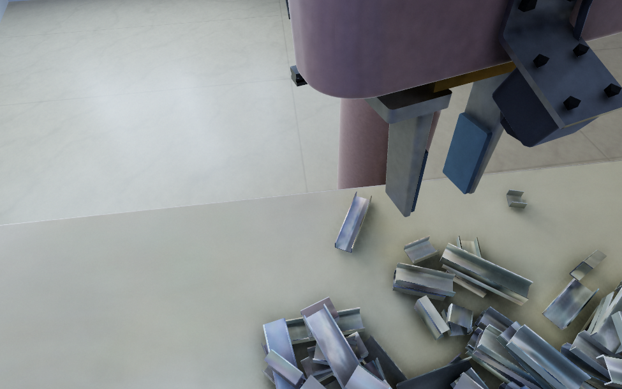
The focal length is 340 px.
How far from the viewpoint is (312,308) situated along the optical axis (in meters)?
0.18

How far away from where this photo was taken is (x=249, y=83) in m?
1.76

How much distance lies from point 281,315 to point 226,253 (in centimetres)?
6.0

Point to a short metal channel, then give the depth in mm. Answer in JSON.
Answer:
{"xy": [421, 245], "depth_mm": 234}

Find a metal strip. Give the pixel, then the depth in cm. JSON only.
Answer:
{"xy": [337, 359], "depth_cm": 16.7}

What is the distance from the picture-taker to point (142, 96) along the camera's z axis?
1715 millimetres

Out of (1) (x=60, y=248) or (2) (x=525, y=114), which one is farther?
(1) (x=60, y=248)

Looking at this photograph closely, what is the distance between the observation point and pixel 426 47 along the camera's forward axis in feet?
0.33

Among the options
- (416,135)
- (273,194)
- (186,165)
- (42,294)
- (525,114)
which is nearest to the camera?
(525,114)

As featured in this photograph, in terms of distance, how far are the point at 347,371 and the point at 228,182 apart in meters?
1.20

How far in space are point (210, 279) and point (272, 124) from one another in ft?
4.46

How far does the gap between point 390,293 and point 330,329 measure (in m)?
0.06

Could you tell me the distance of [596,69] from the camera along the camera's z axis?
103 millimetres

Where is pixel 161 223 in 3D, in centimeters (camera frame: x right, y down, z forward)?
(-11.4, 2.2, 25.8)

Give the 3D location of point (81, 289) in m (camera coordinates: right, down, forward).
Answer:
(-0.152, 0.063, 0.225)

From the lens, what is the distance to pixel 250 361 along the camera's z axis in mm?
192

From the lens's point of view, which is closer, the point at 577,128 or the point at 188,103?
the point at 577,128

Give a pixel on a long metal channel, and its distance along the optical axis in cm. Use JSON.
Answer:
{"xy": [513, 287], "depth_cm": 19.9}

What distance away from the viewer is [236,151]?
4.662 feet

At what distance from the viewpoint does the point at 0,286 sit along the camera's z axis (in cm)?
22.9
